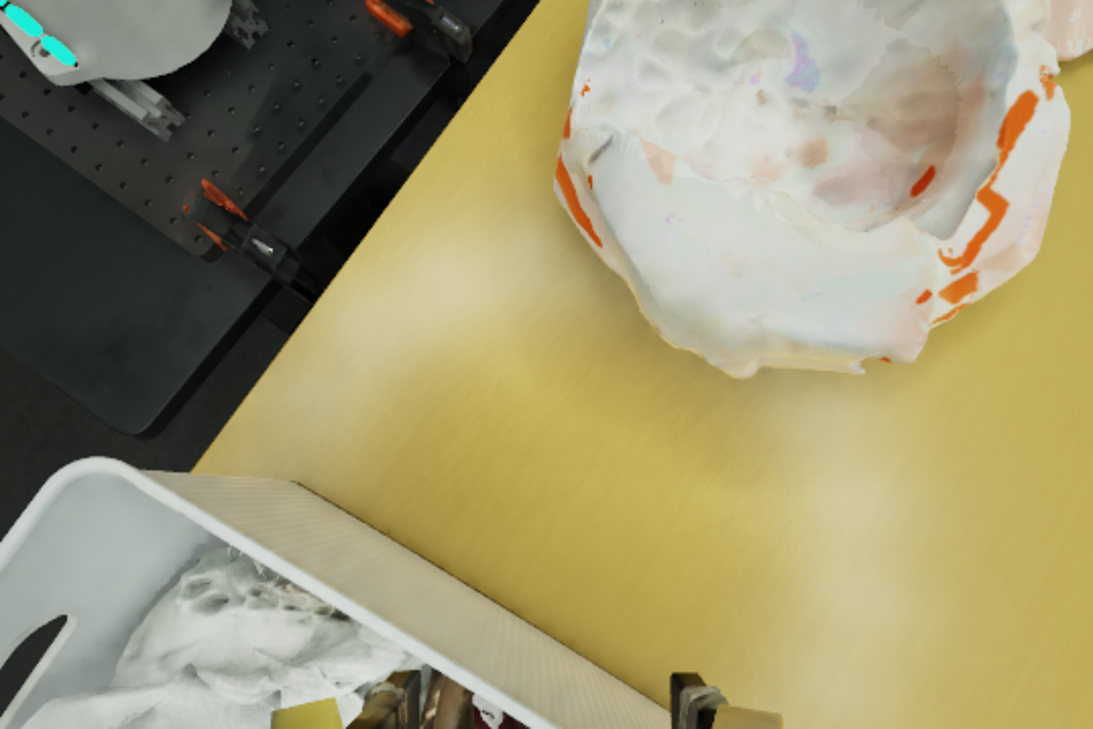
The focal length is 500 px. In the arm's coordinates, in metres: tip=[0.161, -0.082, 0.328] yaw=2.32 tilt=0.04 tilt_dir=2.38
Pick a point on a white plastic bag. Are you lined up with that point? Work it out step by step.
White plastic bag: pixel (737, 220)
Spot straight below the gripper: (543, 555)
Offset right in the picture ≈ 0.101 m
Offset up in the picture ≈ 0.191 m
Picture right, in the arm's axes = (cos(yaw), sin(yaw)) = (cos(2.32), sin(2.32)) = (-0.681, 0.732)
Picture up, in the arm's axes = (-sin(yaw), cos(yaw)) = (-0.732, -0.681)
Move = offset right * picture right + offset up * picture up = 0.101 * (-0.681, 0.732) + 0.191 * (-0.732, -0.681) = (-0.209, -0.056) m
New position = tip + move = (0.161, -0.082) + (-0.209, -0.056) = (-0.048, -0.138) m
Length of the move = sqrt((-0.209)^2 + (-0.056)^2) = 0.216 m
Lined up (within 0.02 m)? 0.216 >= 0.02, so no
